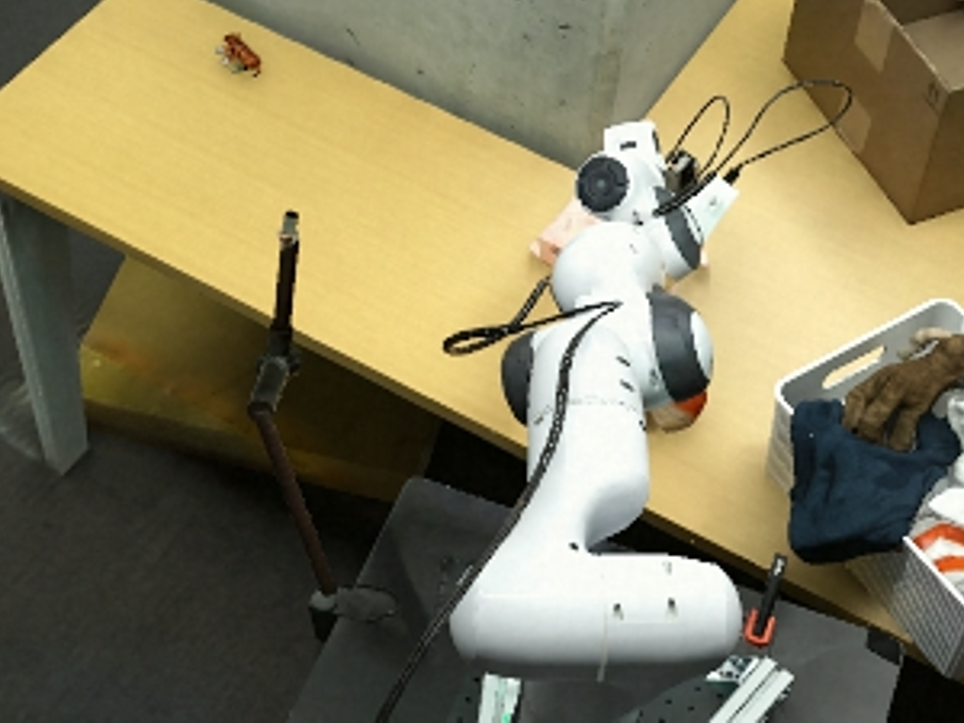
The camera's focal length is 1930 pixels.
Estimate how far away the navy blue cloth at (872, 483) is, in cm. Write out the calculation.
Physical span ~ 16.3 cm
Opposite edges: (794, 480), (934, 486)
Apparent span = sqrt((934 - 794)**2 + (486 - 480)**2) = 140 px
Depth = focal length * physical span / apparent span = 1930 * 16.3 / 140 = 224.7 cm
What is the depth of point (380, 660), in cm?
212.1
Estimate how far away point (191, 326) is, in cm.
334.6
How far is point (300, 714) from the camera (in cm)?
207.2
